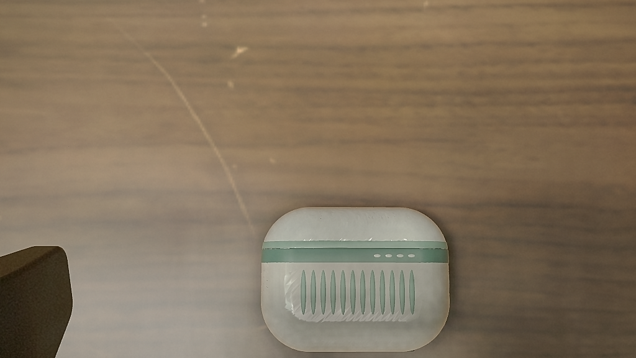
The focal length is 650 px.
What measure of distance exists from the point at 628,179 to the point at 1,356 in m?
0.21

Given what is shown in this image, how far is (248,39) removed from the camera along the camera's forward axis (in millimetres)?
231

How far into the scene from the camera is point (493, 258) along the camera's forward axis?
22.2cm

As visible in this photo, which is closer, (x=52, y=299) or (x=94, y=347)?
(x=52, y=299)

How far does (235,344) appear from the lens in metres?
0.22

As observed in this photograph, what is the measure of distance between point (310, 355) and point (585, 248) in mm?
100

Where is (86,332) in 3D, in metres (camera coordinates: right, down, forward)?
(-0.077, 0.051, 0.215)

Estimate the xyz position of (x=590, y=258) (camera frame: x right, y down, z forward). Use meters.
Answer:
(0.093, 0.027, 0.222)

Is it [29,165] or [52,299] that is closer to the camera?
[52,299]

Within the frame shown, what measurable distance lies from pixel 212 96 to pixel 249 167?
0.093 ft

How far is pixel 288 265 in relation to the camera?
199 mm

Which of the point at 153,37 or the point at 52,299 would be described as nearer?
the point at 52,299

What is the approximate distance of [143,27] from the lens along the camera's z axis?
9.08 inches

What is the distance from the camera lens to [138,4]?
23.2 centimetres

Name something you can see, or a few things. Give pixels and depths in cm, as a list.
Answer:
- white earbud case (348, 273): 19.9 cm

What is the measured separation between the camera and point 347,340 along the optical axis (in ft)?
0.65

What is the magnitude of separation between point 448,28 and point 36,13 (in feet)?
0.48

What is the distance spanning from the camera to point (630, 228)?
22.4 cm
